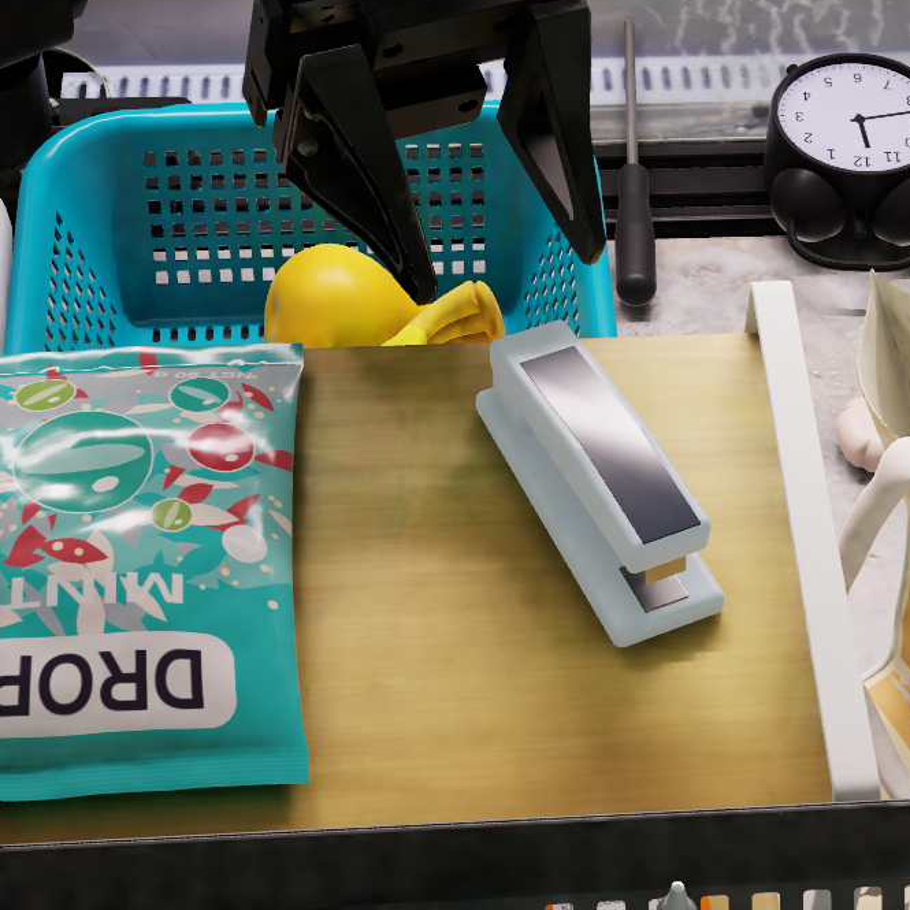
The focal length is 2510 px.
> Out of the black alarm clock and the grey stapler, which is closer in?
The grey stapler
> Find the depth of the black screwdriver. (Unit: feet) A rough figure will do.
4 ft
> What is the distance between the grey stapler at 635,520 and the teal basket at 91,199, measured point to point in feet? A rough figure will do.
2 ft
